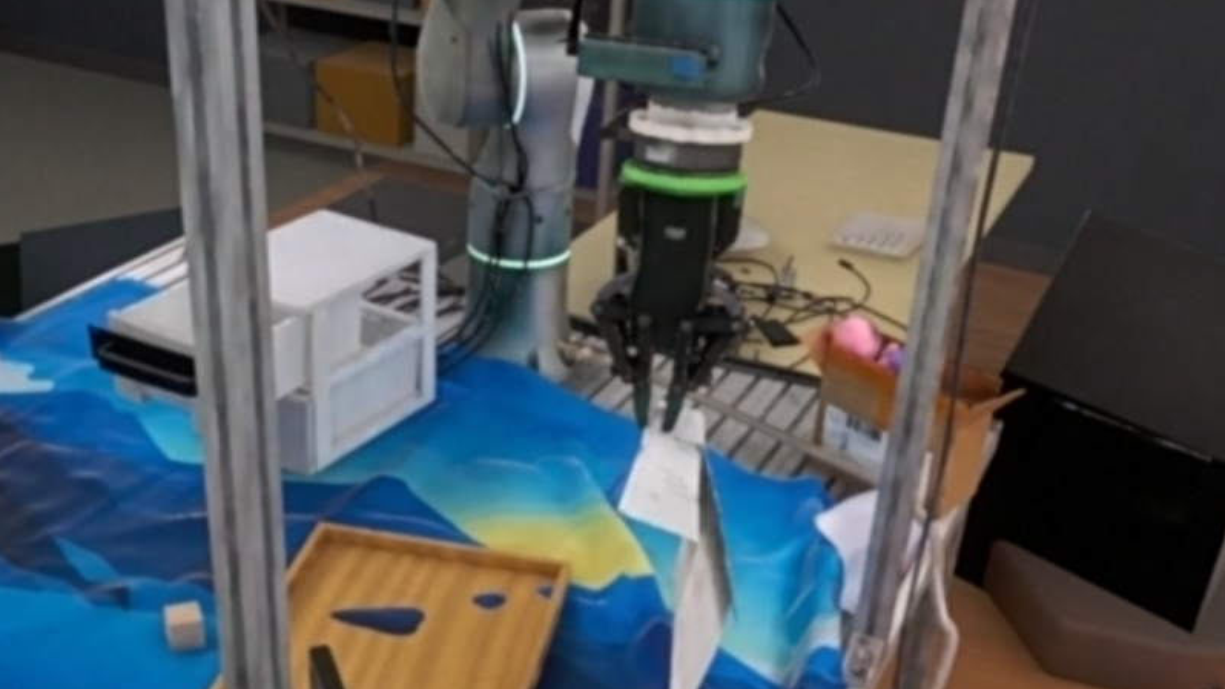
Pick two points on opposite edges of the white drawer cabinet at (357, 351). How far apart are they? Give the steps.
Physical size ~ 26.9 cm
Opposite edges: (350, 218), (362, 443)
Size in pixels = sqrt((362 - 350)**2 + (443 - 218)**2) = 225 px
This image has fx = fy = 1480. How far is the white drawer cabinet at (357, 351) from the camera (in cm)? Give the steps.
Depth = focal length * physical size / size in pixels = 1480 * 26.9 / 225 = 176.9 cm
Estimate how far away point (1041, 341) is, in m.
2.789
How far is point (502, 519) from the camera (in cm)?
156.4
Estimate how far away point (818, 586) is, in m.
1.400
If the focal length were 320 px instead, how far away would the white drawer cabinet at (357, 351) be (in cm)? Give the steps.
Depth = focal length * physical size / size in pixels = 320 * 26.9 / 225 = 38.3 cm
